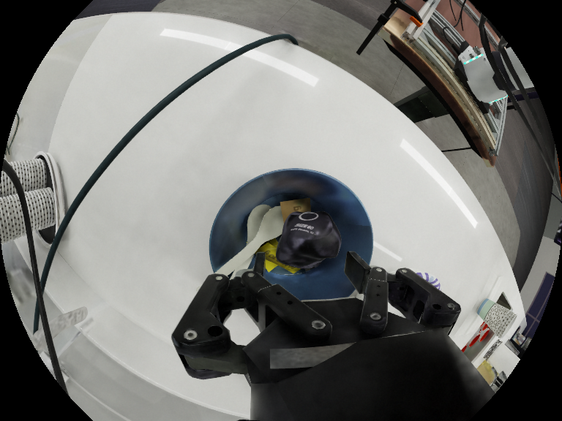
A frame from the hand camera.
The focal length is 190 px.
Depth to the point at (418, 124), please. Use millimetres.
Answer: approximately 1044 mm
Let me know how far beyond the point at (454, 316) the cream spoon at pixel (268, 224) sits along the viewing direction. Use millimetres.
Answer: approximately 178 mm
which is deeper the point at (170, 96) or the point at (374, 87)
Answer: the point at (374, 87)
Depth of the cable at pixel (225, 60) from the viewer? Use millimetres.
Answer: approximately 152 mm
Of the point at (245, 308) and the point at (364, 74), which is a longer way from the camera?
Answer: the point at (364, 74)
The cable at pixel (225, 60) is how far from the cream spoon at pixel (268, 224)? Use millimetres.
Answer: approximately 196 mm
